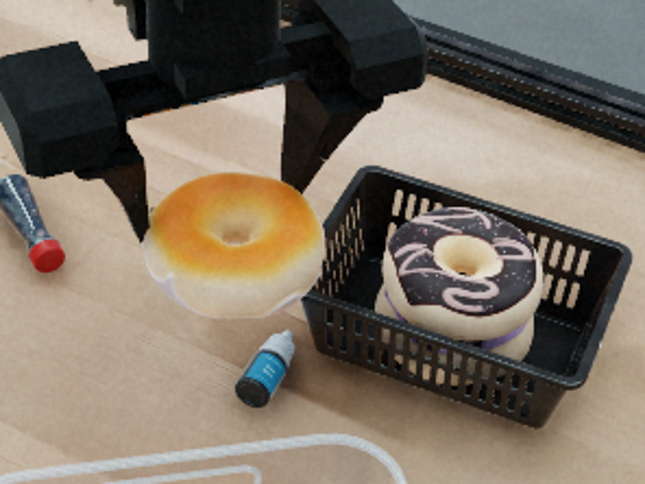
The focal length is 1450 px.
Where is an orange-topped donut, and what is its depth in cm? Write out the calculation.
Location: (262, 277)
Edge pixels: (142, 245), (324, 245)
Apparent size = 324 − 142 = 182 px
Physical size ≈ 8.4 cm
Distance = focal length × physical size ÷ apparent size = 1450 × 8.4 ÷ 182 = 66.9 cm
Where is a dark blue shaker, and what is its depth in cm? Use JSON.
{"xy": [22, 210], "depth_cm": 79.2}
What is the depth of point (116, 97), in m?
0.617
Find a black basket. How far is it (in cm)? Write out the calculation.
Location: (563, 365)
Edge pixels: (425, 390), (492, 201)
Apparent size = √((492 − 425)² + (390 − 201)²) = 201 px
Physical size ≈ 11.0 cm
Distance = focal length × physical size ÷ apparent size = 1450 × 11.0 ÷ 201 = 79.4 cm
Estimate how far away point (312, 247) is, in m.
0.661
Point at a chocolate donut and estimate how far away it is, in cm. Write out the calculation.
Location: (443, 245)
Edge pixels: (383, 273), (542, 273)
Apparent size = 542 − 383 = 159 px
Physical size ≈ 7.9 cm
Distance = focal length × physical size ÷ apparent size = 1450 × 7.9 ÷ 159 = 72.0 cm
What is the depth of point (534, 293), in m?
0.716
